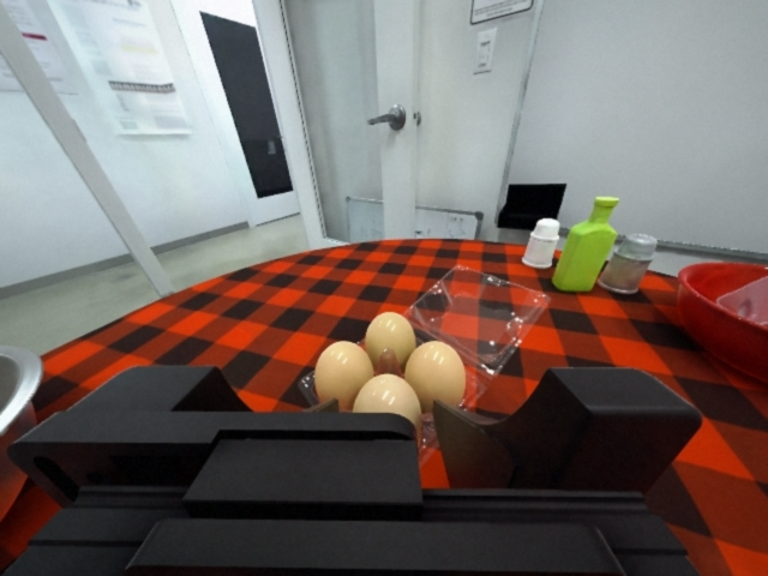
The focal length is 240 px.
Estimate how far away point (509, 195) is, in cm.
104.2
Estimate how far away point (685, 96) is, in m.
0.688
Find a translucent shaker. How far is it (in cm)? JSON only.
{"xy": [621, 267], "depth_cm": 30.9}
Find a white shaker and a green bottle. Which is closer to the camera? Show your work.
White shaker: pixel (543, 258), depth ≈ 37.8 cm
Green bottle: pixel (593, 253), depth ≈ 29.6 cm
Compare the depths: 29.6 < 37.8
Answer: green bottle
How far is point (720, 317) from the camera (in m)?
0.200
